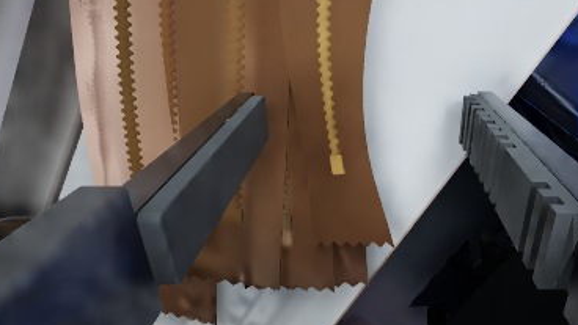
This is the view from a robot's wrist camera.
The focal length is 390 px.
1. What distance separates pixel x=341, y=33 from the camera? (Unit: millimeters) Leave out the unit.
103
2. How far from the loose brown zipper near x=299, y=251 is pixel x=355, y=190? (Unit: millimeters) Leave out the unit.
29
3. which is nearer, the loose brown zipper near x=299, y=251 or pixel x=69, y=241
pixel x=69, y=241
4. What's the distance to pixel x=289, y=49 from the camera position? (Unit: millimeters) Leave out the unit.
109
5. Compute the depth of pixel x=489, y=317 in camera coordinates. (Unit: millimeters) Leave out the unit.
557
